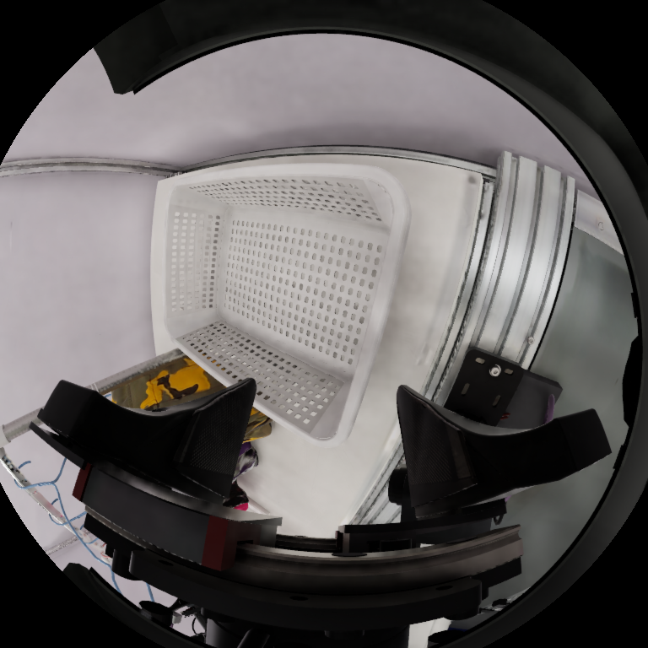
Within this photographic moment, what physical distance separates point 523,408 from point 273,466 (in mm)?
478

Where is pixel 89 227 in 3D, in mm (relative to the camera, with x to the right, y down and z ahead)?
(-565, -233, 376)

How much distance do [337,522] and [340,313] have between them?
465mm

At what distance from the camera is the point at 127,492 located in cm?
2.3

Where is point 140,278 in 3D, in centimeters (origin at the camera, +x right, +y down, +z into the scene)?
(-51.5, -12.9, 55.7)

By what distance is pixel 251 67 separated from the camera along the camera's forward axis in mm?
128

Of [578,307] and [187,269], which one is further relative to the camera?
[187,269]

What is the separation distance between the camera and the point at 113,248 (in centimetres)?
45.6

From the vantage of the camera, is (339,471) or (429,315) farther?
(339,471)

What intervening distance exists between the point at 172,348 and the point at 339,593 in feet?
2.287

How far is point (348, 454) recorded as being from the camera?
0.358 meters

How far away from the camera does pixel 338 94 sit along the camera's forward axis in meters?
0.171

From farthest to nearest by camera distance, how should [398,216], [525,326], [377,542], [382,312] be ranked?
1. [525,326]
2. [382,312]
3. [398,216]
4. [377,542]

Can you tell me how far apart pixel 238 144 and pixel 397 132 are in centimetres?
29.9

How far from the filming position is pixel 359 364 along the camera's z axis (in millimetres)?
189

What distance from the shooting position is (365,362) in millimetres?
185

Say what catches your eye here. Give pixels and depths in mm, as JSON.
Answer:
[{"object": "white plastic basket", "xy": [377, 180], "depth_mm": 148}]

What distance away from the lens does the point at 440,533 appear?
0.375 ft
